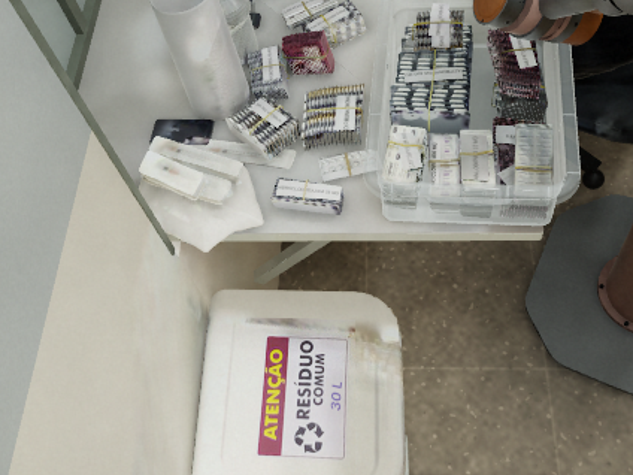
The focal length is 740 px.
How far does the surface at 572,321 lie from the point of view of this shot?
a. 3.41 metres b. 1.71 metres
-> b
I'd like to know the distance between the tall white cylinder at 218,79 and the white waste bin at 320,360.
a. 0.47 metres b. 0.95 metres c. 0.23 metres
-> a
Work out how far the surface at 581,67 is from the camera's viewpoint.
a. 0.70 metres b. 2.04 metres c. 1.00 metres d. 1.43 metres
-> d
The surface at 626,5 and the tall white cylinder at 218,79: which is further from the camera?
a. the tall white cylinder at 218,79 b. the surface at 626,5
-> a
